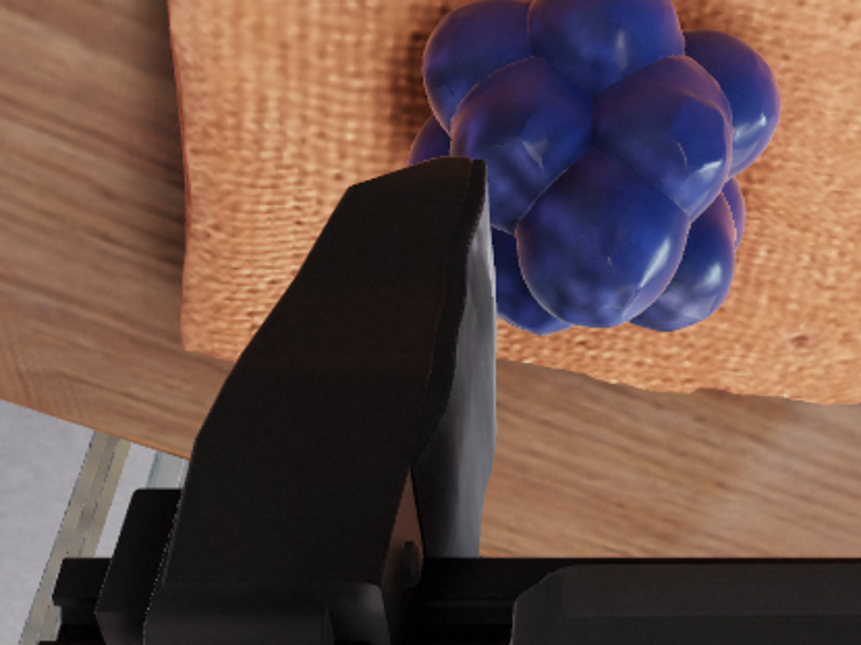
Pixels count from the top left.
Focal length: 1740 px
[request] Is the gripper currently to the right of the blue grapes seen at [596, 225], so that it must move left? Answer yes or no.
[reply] yes
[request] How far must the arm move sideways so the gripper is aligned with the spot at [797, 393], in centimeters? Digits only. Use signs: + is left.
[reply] -1.1
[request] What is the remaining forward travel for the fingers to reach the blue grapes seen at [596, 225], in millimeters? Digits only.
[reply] 27
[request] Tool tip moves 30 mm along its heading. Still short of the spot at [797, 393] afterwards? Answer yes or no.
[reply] yes
